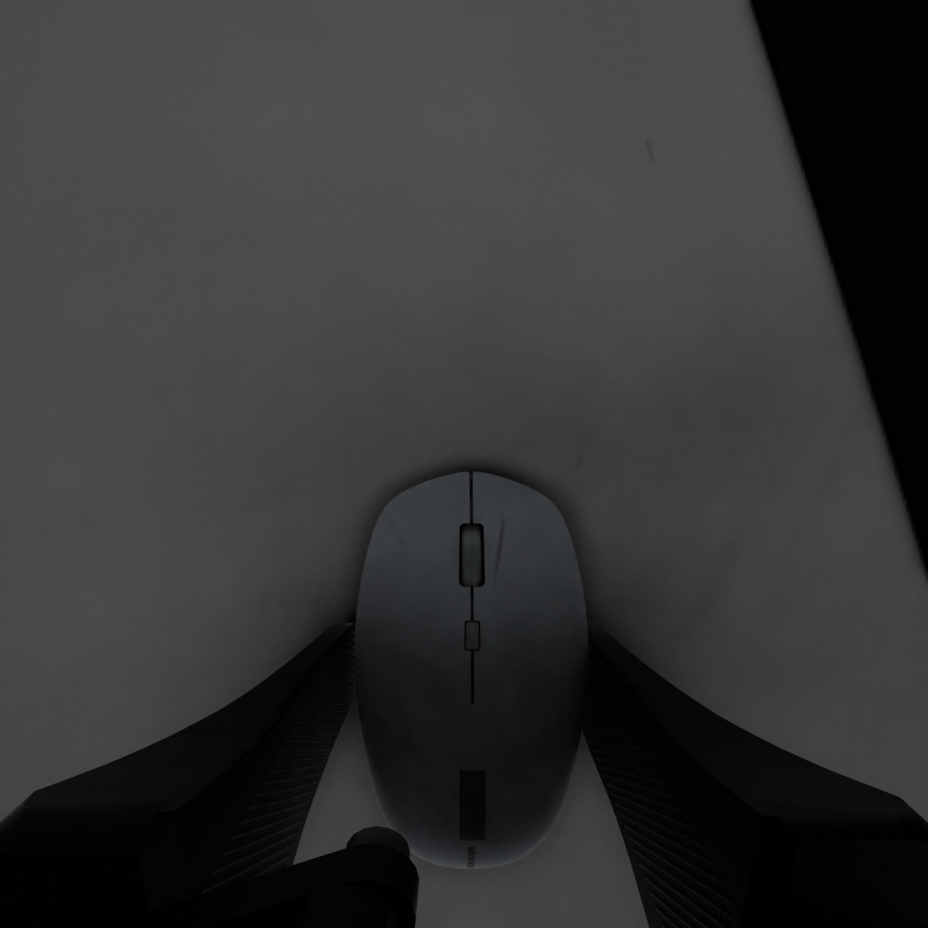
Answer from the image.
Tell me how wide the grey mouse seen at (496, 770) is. The real-world width of the grey mouse seen at (496, 770) is close to 5.7 centimeters.
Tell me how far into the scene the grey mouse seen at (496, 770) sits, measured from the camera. The camera depth at the grey mouse seen at (496, 770) is 8.2 centimeters.
